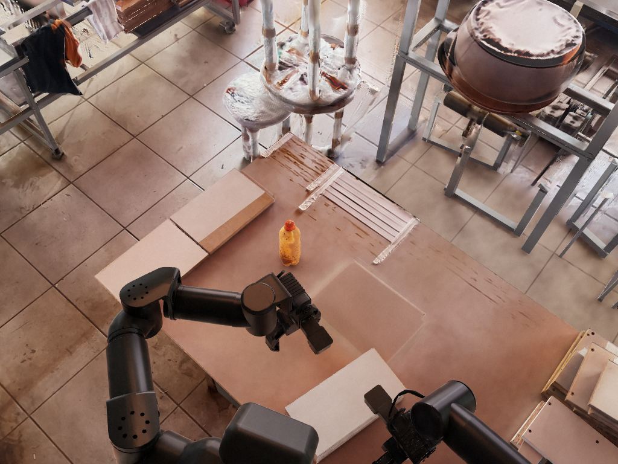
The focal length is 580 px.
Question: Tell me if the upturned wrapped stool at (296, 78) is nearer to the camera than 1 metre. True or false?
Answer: false

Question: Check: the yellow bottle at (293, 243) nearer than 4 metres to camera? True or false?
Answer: true

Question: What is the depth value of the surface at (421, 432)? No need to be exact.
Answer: around 1.1 metres

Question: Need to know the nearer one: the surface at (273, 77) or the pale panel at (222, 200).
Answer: the pale panel at (222, 200)

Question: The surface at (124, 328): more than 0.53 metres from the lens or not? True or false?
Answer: true

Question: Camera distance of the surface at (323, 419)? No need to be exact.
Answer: around 1.5 metres

